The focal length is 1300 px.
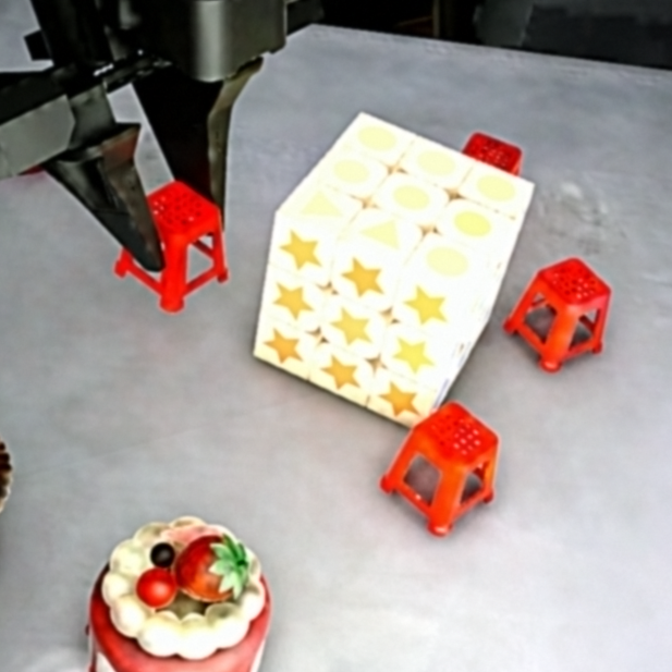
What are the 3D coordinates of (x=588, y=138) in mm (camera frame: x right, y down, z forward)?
(151, -117, 777)

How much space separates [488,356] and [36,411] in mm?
217

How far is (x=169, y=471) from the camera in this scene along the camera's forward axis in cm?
55.3

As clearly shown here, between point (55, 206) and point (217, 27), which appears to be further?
point (55, 206)

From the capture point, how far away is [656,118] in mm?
805

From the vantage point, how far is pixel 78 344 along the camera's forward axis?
59.6 cm

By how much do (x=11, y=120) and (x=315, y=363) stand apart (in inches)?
7.39

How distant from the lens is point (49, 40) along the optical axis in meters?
0.517

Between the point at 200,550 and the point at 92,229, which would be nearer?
the point at 200,550

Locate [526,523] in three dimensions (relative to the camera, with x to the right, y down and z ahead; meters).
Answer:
(0.083, 0.082, 0.563)

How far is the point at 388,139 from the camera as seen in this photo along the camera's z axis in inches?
23.39

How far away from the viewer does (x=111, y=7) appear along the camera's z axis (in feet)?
1.590

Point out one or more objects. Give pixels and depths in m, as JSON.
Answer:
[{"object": "red toy stool", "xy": [185, 199], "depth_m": 0.565}, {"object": "puzzle cube", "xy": [402, 283], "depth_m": 0.540}]

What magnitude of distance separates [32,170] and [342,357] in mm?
205

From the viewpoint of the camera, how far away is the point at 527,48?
3.215ft

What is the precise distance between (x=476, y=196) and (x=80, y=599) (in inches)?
9.51

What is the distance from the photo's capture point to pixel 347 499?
55.7cm
